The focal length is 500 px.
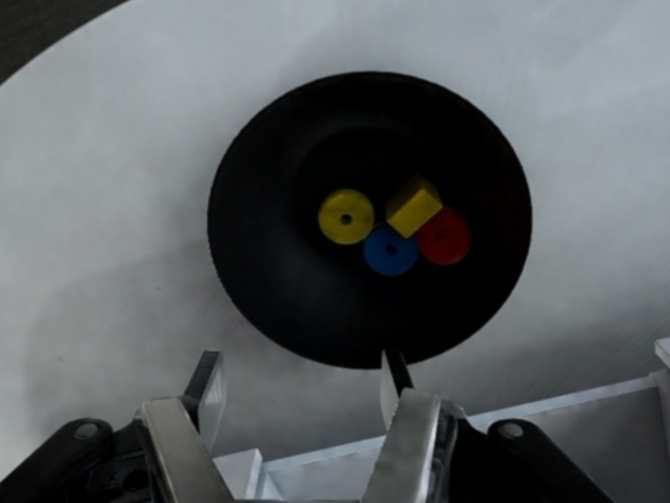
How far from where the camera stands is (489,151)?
271 mm

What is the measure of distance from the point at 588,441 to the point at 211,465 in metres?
0.279

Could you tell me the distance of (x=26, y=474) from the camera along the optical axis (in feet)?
0.358

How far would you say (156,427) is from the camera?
0.116 meters

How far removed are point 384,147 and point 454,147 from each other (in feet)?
0.139

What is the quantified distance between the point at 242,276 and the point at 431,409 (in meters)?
0.197

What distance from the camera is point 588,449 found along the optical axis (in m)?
0.310

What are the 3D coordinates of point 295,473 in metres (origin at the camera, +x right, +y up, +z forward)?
(-0.026, -0.143, 0.330)

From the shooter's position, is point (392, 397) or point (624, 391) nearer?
point (392, 397)

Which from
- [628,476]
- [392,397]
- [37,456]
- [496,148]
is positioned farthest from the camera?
[628,476]

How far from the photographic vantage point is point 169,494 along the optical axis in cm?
9.1

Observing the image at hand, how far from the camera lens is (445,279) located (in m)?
0.324

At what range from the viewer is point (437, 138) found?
0.976 ft

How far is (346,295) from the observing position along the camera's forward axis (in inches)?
13.39

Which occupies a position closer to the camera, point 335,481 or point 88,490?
point 88,490

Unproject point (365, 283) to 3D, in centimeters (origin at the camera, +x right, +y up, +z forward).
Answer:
(2.1, -2.1, 34.3)

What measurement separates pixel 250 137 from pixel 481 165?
0.430 ft

